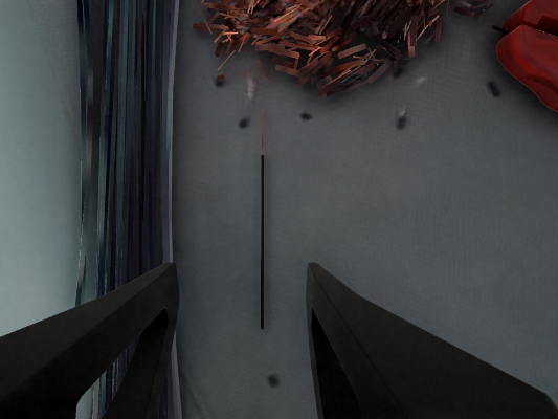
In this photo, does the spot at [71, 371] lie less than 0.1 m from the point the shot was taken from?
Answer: Yes.
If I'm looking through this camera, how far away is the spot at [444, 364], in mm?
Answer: 55 mm.
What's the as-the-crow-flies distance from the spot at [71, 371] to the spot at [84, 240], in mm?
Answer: 106 mm.
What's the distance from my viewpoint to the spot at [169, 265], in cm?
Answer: 11.2 cm.
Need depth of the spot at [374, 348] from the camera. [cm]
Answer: 6.0 cm.
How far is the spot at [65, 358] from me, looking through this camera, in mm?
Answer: 58 mm.
